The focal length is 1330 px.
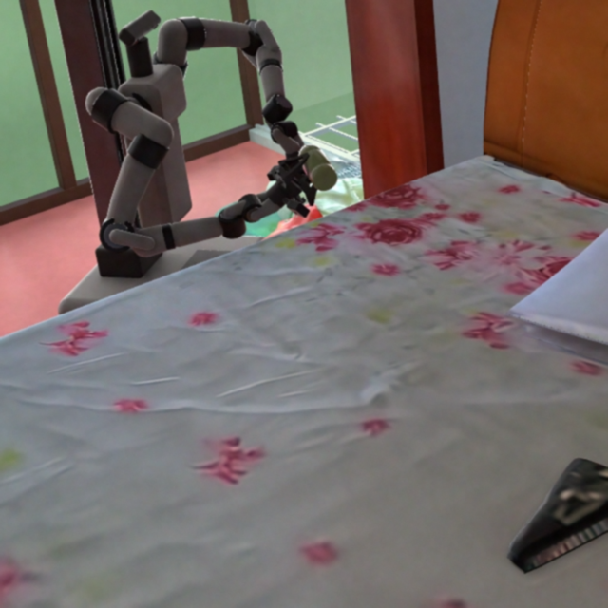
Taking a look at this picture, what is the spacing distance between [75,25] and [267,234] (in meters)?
1.08

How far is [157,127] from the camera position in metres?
3.20

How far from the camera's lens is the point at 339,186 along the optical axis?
420.1cm

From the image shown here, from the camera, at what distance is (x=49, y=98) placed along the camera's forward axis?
453.7 centimetres

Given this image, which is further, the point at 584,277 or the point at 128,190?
the point at 128,190

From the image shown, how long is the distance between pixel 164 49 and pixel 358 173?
43.78 inches

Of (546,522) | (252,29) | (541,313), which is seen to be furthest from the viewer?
(252,29)

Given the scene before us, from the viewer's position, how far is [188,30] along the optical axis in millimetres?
3435

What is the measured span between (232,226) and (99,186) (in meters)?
0.46

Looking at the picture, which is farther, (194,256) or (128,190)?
(194,256)

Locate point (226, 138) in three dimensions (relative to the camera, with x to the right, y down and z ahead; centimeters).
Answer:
(-29.2, -62.4, 499.3)

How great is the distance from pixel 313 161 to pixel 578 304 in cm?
100.3

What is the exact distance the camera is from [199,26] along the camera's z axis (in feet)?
11.36

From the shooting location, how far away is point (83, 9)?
328.8 cm

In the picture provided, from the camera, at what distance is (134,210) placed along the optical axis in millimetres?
3261

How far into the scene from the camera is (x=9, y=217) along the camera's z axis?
4.60 meters

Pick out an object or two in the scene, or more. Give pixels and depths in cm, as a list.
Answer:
- flat dark angular slab (569, 506): 198.7 cm
- olive green bottle (314, 166): 321.2 cm

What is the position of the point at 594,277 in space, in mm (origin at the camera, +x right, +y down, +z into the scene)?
(538, -48, 2459)
